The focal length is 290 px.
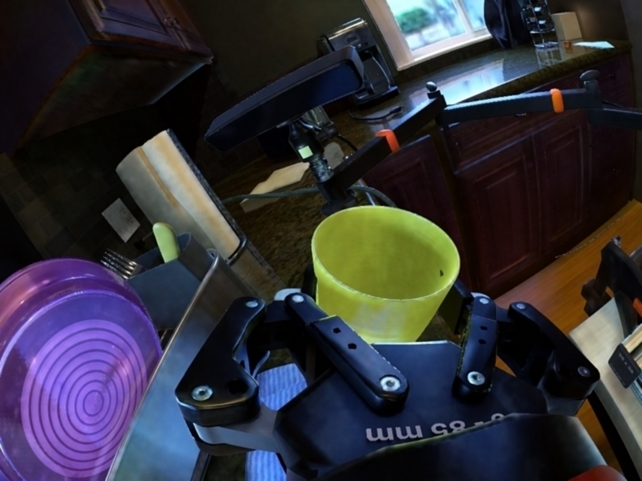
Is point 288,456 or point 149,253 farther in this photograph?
point 149,253

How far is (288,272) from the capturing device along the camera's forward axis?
43.0 centimetres

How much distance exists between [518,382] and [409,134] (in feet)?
1.056

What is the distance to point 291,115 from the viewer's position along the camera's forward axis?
0.778 feet

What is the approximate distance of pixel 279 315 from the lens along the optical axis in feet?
0.370

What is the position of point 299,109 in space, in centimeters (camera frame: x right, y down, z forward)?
(-1.9, -11.3, 23.0)

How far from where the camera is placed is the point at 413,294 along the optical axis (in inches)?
7.16

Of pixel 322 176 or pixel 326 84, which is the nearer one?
pixel 326 84

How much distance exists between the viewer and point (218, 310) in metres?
0.261

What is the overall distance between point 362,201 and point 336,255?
1.059ft

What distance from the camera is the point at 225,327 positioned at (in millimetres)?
94

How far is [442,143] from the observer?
2.435ft

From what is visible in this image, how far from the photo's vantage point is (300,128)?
10.22 inches

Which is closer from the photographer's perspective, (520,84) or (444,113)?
(444,113)

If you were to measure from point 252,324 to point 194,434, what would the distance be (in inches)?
1.78

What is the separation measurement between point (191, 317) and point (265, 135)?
865mm

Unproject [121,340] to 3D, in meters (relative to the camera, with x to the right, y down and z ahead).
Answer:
(-0.136, 0.068, 0.156)
